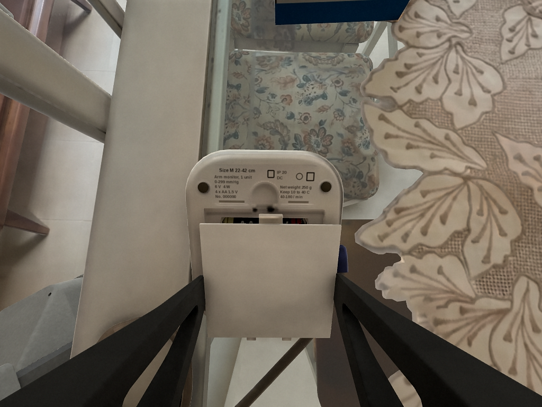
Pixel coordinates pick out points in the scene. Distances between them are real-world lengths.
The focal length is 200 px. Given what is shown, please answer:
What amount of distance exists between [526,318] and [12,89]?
43.4 cm

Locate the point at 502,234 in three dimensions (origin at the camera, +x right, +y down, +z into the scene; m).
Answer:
(0.207, 0.028, 0.177)

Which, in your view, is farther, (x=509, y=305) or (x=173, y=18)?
(x=173, y=18)

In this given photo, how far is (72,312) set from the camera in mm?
599

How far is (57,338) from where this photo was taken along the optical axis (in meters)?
0.550

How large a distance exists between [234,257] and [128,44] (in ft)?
0.830

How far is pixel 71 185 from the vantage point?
100.5 centimetres

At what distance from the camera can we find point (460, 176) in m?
0.184

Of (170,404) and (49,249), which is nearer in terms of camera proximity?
(170,404)

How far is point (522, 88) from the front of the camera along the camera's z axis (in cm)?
19.8

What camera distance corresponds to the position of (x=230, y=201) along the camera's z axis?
117 millimetres

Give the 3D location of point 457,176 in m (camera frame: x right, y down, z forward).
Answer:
(0.173, -0.025, 0.184)

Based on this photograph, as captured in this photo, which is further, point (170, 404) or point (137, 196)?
point (137, 196)

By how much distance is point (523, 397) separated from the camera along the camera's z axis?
0.132 ft

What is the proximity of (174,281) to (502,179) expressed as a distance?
0.313m

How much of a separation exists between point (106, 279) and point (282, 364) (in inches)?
6.53

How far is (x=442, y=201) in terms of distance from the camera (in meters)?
0.181
